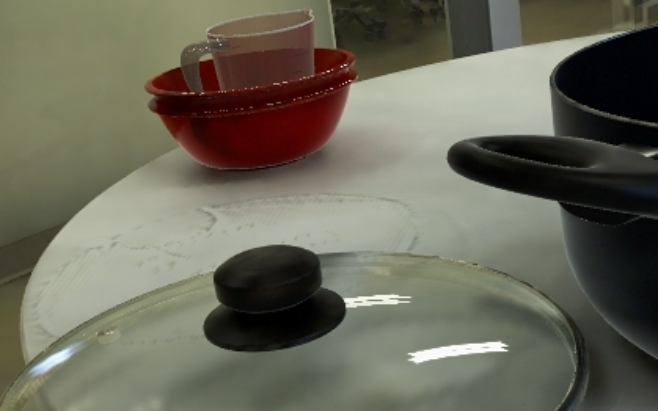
Prompt: Looking at this photo, is the point at (x=33, y=345) or the red bowl seen at (x=230, y=140) farther from where the picture was taken?
Response: The red bowl seen at (x=230, y=140).

Prompt: Tell me the distance between the camera and the point at (x=413, y=217). Don't use digits.
Response: Six hundred thirteen millimetres.

Prompt: How far from the camera would you say the point at (x=398, y=228) is? Don't use digits.
Response: Five hundred ninety-eight millimetres.

Prompt: The point at (x=655, y=192) or the point at (x=482, y=132), farther from camera?
Response: The point at (x=482, y=132).

